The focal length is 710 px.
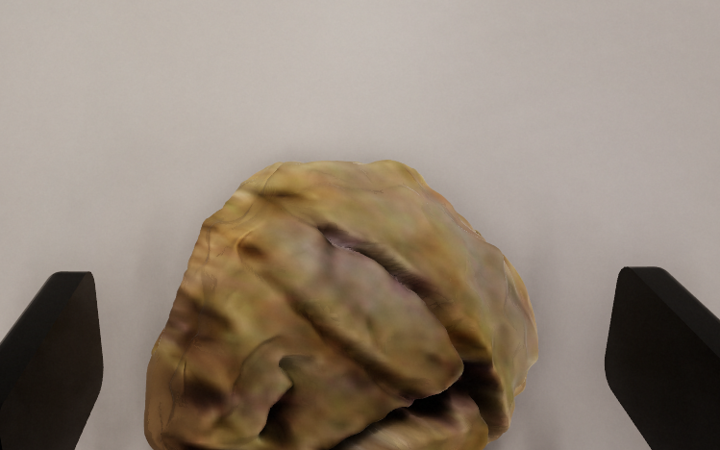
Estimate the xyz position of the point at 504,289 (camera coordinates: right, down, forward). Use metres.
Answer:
(0.026, 0.012, 0.133)

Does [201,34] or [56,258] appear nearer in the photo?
[56,258]

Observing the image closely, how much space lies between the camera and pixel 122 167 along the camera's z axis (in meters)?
0.175

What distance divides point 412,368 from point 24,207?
10.8 centimetres

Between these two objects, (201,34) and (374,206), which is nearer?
(374,206)

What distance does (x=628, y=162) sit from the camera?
0.186 m

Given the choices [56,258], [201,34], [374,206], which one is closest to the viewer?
[374,206]

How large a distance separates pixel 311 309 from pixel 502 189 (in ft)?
0.254

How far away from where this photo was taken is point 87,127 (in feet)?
0.585

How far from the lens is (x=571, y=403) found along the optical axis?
16.3 cm

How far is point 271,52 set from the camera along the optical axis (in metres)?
0.190

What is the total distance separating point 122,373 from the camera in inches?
6.18

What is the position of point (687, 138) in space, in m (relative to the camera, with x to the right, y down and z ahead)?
(0.084, -0.022, 0.190)

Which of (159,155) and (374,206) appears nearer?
(374,206)

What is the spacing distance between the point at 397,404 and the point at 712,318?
48mm

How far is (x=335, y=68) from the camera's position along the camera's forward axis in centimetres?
19.0

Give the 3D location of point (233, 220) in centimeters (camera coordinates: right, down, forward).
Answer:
(-2.5, -0.1, 13.8)

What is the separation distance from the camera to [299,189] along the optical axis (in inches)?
5.29

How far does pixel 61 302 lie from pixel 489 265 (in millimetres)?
76

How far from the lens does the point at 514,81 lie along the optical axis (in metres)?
0.192

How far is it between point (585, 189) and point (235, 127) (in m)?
0.090

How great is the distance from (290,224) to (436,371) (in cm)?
3.6

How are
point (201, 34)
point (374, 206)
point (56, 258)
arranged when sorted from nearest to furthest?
point (374, 206), point (56, 258), point (201, 34)
